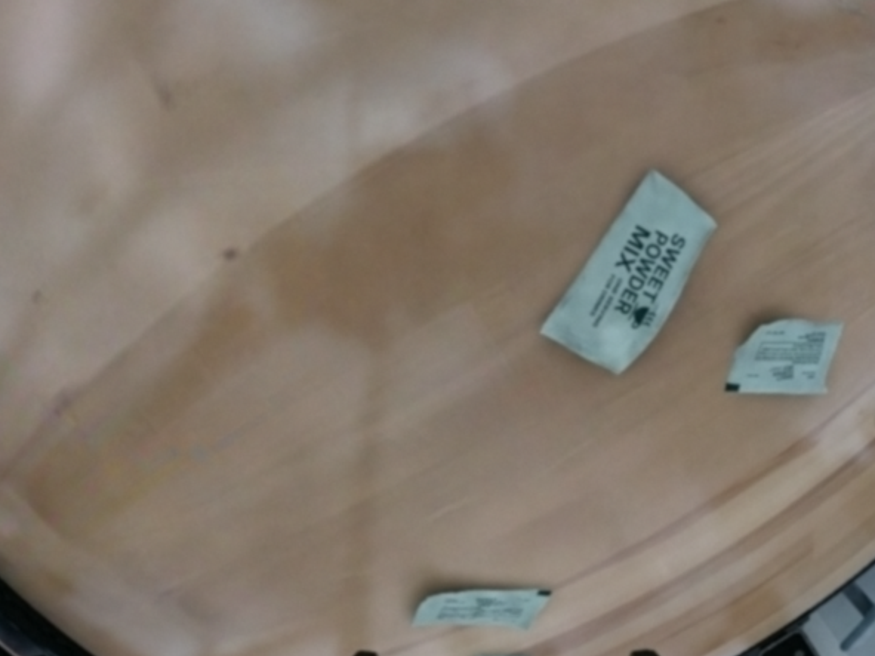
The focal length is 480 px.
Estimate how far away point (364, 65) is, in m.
0.11
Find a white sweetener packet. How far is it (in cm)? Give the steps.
Pixel: (658, 261)
Opposite edges: (582, 355), (689, 198)
Span in the image = √((689 − 582)² + (355 − 198)²) = 190 px
True span ≈ 5.9 cm
Distance from the camera = focal length × true span / span in the image = 480 × 5.9 / 190 = 14.9 cm
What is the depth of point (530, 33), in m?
0.11
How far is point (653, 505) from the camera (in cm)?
18.9
